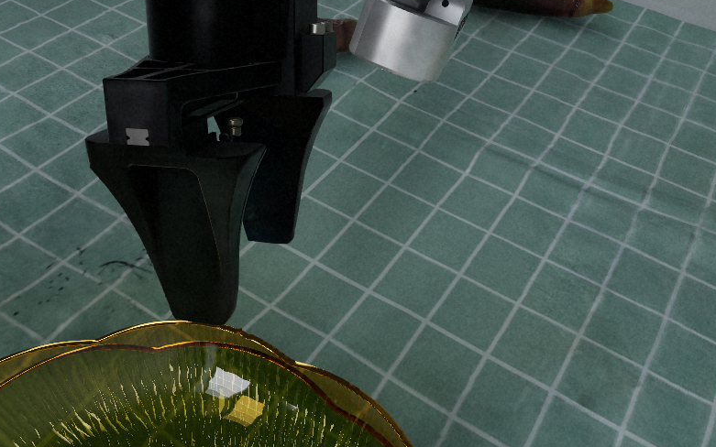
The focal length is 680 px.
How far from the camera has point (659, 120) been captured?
1.929 feet

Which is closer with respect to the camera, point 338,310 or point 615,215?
point 338,310

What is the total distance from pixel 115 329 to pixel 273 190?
12.6 centimetres

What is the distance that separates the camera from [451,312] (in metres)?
0.408

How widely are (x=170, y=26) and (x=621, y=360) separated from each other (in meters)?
0.312

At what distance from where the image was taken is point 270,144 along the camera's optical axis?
307 millimetres

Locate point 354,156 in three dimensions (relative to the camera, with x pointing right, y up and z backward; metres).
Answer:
(-0.003, 0.050, -0.501)

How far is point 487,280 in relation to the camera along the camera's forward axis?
43.1cm

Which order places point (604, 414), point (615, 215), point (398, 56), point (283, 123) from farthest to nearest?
point (615, 215) > point (604, 414) > point (283, 123) > point (398, 56)

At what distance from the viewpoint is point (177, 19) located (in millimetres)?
226

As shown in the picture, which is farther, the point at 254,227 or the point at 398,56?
the point at 254,227

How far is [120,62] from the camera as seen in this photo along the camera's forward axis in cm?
54.8

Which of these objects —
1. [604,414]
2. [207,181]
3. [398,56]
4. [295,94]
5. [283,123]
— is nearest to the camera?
[398,56]

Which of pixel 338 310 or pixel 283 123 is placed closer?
pixel 283 123

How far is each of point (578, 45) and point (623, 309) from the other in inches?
12.89

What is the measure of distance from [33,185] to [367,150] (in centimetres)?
23.4

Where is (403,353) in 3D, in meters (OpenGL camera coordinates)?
(0.025, -0.073, -0.381)

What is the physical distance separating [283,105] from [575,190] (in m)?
0.278

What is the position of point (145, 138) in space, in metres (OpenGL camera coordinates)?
(-0.062, 0.025, -0.193)

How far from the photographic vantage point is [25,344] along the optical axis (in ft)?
1.127

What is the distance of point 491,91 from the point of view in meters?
0.589

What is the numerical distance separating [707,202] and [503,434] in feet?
0.901

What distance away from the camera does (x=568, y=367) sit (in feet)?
1.283
